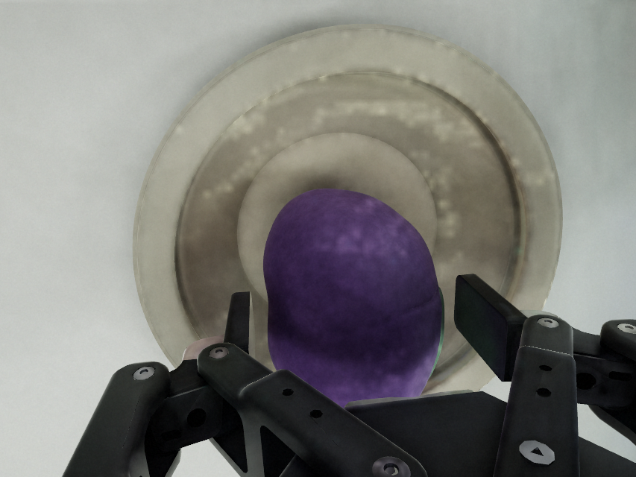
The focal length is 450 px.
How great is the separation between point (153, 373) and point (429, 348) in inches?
3.56

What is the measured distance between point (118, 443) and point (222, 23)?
14.9 cm

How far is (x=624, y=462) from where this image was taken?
0.084 m

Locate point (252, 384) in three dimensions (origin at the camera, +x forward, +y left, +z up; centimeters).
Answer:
(9.6, 1.4, -3.2)

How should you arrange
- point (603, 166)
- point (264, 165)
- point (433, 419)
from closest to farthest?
point (433, 419) < point (264, 165) < point (603, 166)

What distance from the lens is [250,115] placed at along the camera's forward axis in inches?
6.23

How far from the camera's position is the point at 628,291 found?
0.229 meters

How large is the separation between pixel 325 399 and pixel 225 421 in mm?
39

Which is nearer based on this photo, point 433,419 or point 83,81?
point 433,419

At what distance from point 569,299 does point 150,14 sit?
227 mm

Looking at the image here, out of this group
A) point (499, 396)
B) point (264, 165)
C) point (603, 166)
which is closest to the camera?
point (264, 165)

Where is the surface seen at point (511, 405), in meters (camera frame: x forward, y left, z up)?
(0.089, -0.038, -0.033)

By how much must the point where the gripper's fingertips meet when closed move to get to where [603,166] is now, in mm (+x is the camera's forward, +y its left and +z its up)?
(33, -117, 55)

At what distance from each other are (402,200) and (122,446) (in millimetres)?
147

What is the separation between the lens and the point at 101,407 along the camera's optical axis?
9.6cm

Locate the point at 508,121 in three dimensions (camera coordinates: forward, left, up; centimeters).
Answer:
(15.7, -6.5, 4.0)

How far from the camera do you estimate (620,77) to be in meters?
0.198

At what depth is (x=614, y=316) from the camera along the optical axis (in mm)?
232

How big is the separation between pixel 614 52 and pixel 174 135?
0.185 m

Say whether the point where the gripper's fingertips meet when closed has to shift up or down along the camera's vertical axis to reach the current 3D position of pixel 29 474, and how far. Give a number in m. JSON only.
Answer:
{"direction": "down", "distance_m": 0.092}

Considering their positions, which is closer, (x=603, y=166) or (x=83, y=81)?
(x=83, y=81)

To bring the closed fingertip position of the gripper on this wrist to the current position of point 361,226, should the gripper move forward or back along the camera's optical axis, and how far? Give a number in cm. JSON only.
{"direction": "back", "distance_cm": 3.1}

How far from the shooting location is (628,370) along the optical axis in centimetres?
11.8

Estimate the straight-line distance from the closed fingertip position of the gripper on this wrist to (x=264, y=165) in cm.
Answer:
6.4

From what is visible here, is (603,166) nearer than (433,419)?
No

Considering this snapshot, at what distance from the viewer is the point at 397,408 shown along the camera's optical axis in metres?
0.098

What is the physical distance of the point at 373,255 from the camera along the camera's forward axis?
14.0cm
